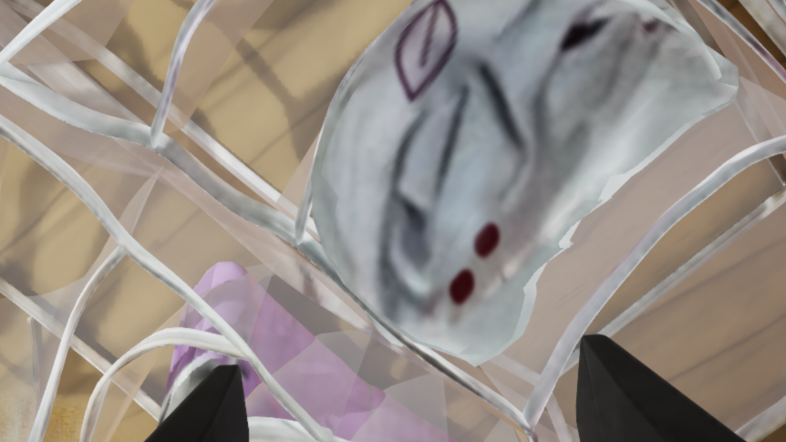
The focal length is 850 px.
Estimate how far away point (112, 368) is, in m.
0.162
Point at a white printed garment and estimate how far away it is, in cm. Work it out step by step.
Pixel: (457, 214)
Opposite edges: (383, 32), (586, 215)
Size in the image = √((586 − 383)² + (215 − 32)²) = 273 px
True size ≈ 4.5 cm
Depth = focal length × true size / size in the image = 850 × 4.5 / 273 = 14.0 cm
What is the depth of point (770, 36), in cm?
22.3
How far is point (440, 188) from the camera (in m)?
0.137
